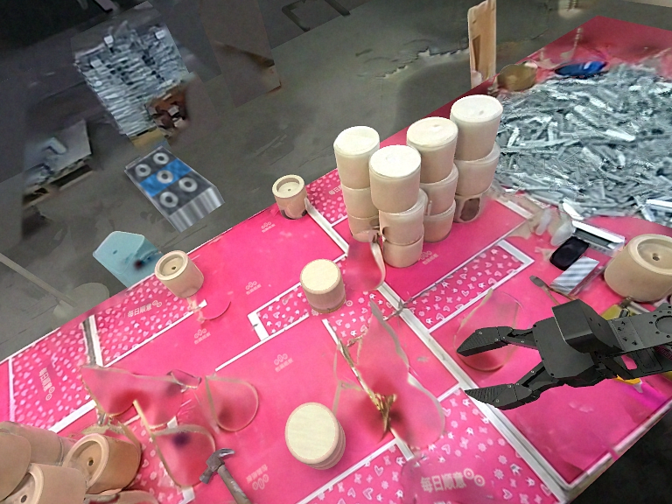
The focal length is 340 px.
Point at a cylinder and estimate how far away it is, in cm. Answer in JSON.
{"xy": [647, 262], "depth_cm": 80.6}
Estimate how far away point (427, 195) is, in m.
0.981
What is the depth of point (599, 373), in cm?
41.4
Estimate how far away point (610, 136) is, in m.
1.130
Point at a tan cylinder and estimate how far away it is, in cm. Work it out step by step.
Pixel: (120, 465)
Edge pixels: (65, 456), (134, 475)
Apparent span = sqrt((134 - 65)^2 + (475 - 456)^2) = 72 px
Actual span ≈ 17.5 cm
Distance from the camera = focal length * actual span / apparent span = 340 * 17.5 / 72 = 82.6 cm
